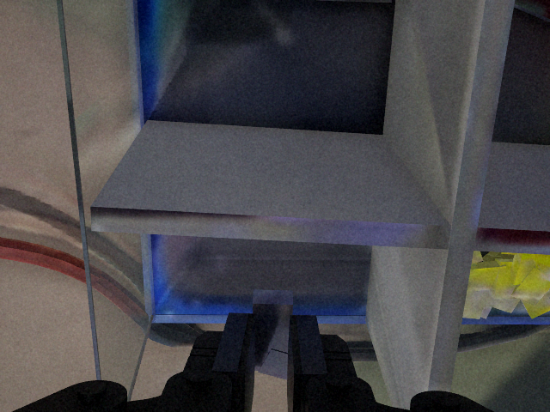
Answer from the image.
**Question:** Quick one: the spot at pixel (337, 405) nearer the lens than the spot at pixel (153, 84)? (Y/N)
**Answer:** Y

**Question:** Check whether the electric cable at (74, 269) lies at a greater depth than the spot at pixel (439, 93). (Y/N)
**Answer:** Y

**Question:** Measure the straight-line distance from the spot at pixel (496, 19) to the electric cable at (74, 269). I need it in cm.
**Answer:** My estimate is 18.1 centimetres.

